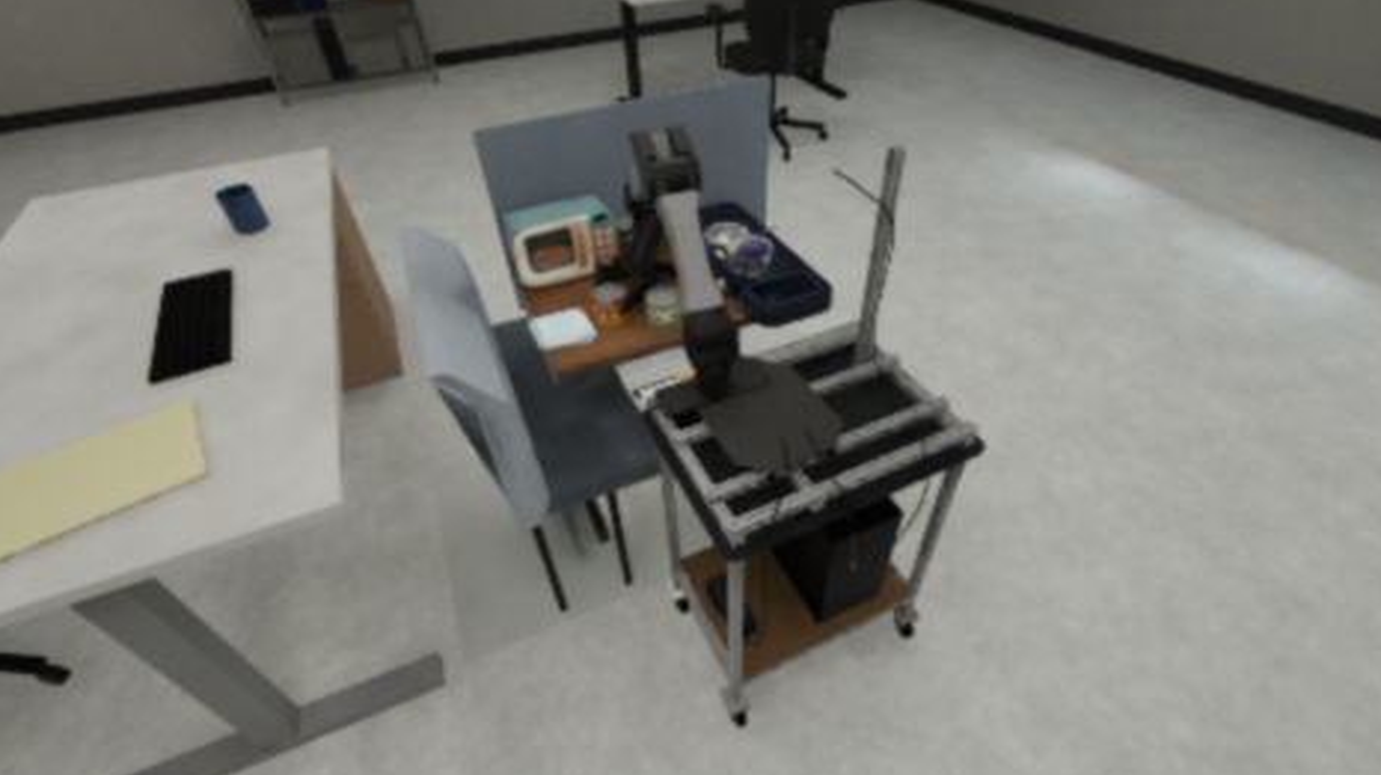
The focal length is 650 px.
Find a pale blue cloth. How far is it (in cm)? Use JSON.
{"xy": [559, 322], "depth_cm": 130.7}
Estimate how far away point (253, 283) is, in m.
1.407
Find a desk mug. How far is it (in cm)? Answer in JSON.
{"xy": [247, 218], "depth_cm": 154.5}
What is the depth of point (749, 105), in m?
1.491
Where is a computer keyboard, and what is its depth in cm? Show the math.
Pixel: (209, 295)
Opposite edges: (157, 326), (231, 326)
Apparent span = 231 - 157 = 74 px
Actual span ≈ 14.1 cm
Depth = focal length · actual span / apparent span = 650 · 14.1 / 74 = 123.9 cm
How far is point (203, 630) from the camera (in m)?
1.137
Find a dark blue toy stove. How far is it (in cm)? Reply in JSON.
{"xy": [773, 292], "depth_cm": 135.2}
